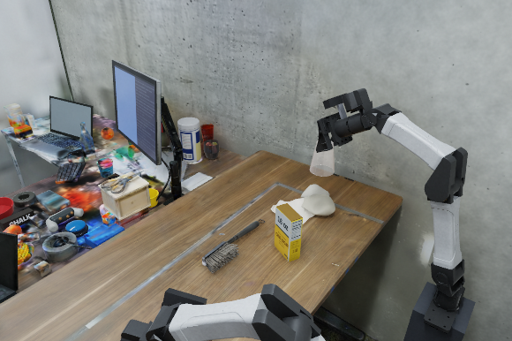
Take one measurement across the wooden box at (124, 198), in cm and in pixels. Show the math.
True span ≈ 18.5 cm
Edges: (103, 204), (149, 193)
Apparent span = √((149 − 103)² + (204 − 193)²) = 47 px
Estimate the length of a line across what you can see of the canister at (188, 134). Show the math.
True span ≈ 22.9 cm
Edges: (188, 117), (190, 162)
Apparent span = √((190 − 188)² + (162 − 117)²) = 45 px
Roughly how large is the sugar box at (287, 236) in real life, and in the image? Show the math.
True span ≈ 18.4 cm
Edges: (287, 260), (289, 206)
Apparent span = √((289 − 287)² + (260 − 206)²) = 54 px
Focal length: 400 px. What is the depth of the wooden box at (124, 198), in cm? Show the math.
Depth = focal length × true span ÷ apparent span = 400 × 18.5 ÷ 47 = 157.4 cm
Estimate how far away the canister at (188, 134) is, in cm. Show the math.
Depth = focal length × true span ÷ apparent span = 400 × 22.9 ÷ 45 = 203.6 cm
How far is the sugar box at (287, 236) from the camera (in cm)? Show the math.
Depth = focal length × true span ÷ apparent span = 400 × 18.4 ÷ 54 = 136.3 cm
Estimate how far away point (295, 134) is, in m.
1.889
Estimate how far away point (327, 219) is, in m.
1.533
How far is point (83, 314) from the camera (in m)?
1.134
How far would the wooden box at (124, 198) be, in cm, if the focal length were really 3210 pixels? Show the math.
Depth = focal length × true span ÷ apparent span = 3210 × 18.5 ÷ 47 = 1263.5 cm
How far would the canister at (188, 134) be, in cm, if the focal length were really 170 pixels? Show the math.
Depth = focal length × true span ÷ apparent span = 170 × 22.9 ÷ 45 = 86.5 cm
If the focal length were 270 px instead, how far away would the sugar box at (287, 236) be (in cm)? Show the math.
Depth = focal length × true span ÷ apparent span = 270 × 18.4 ÷ 54 = 92.0 cm
